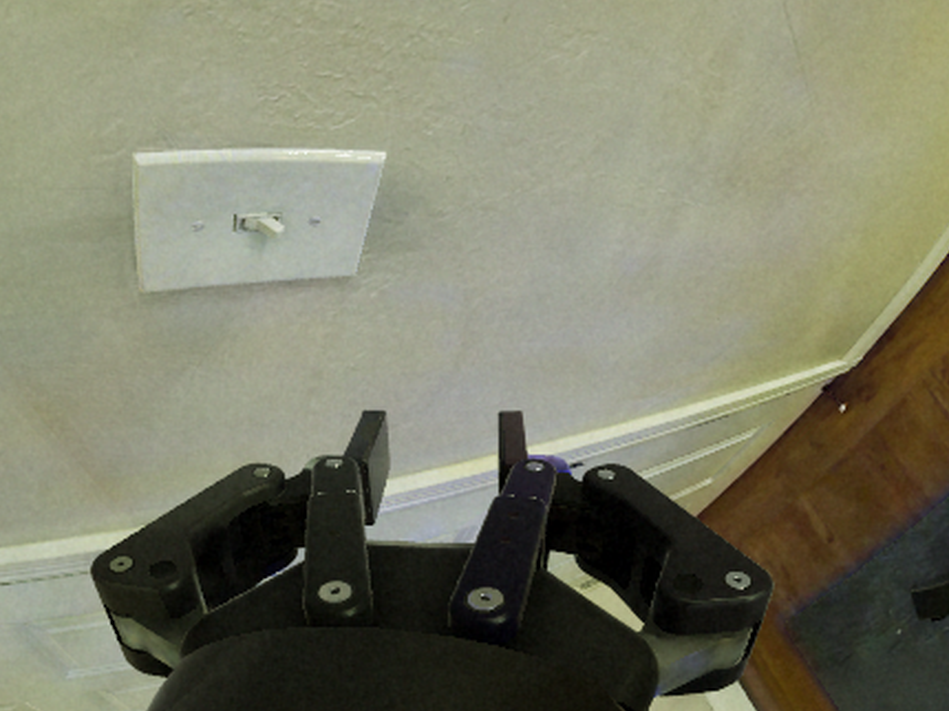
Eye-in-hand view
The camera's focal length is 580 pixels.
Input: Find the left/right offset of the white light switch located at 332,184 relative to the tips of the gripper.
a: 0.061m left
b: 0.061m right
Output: a: 0.061m left
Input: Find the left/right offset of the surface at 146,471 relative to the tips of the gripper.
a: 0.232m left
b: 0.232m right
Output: a: 0.232m left
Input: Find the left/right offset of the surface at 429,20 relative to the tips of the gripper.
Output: 0.011m left.
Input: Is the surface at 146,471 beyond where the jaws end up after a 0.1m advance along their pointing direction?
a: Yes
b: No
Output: a: Yes
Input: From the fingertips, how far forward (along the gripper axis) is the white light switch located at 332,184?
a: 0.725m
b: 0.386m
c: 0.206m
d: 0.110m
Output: d: 0.110m
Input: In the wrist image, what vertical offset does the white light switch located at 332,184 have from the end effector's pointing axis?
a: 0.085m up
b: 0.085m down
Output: a: 0.085m up
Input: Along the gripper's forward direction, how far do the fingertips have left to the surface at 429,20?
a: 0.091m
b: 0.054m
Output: a: 0.091m
